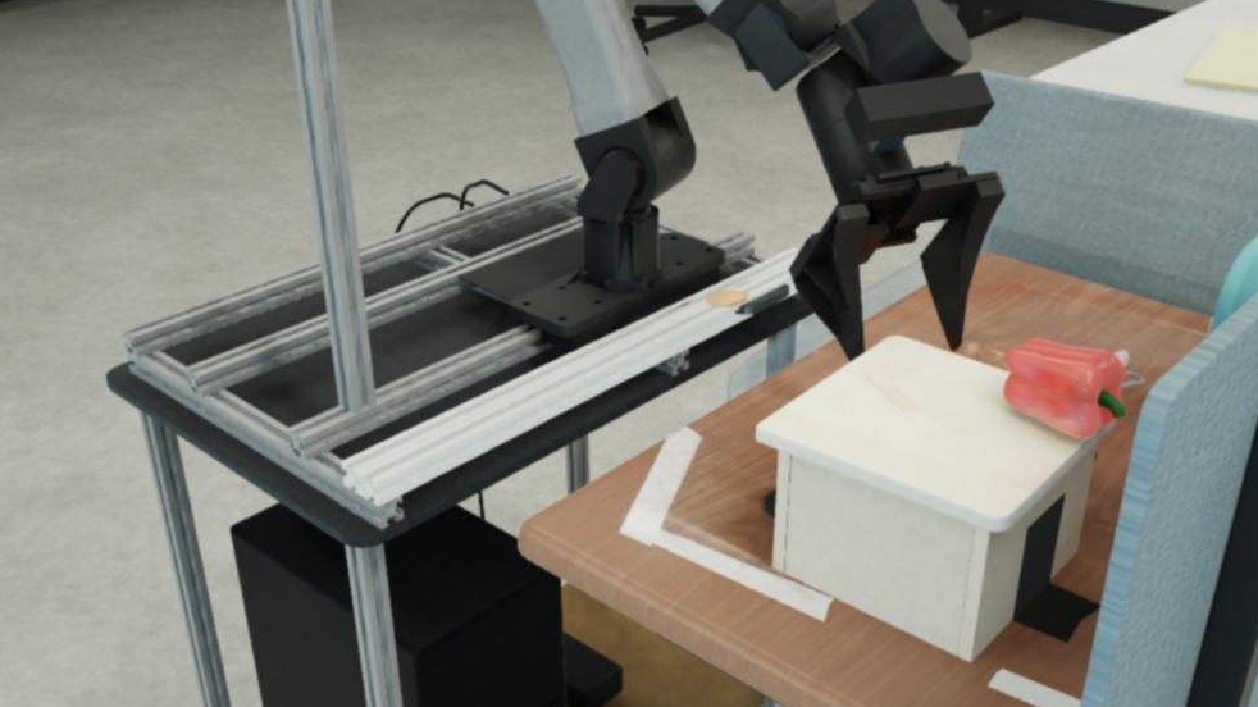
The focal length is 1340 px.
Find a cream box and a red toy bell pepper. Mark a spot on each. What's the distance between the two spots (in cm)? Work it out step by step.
Cream box: at (944, 509), depth ≈ 69.4 cm
Red toy bell pepper: at (1072, 404), depth ≈ 73.0 cm
Offset across the image ≈ 9.4 cm
Depth offset = 73.0 − 69.4 = 3.6 cm
Total distance = √(offset across the image² + depth offset²) = √(9.4² + 3.6²) = 10.1 cm
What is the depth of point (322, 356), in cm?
110.7
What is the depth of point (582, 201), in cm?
104.9
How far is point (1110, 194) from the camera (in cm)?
119.5
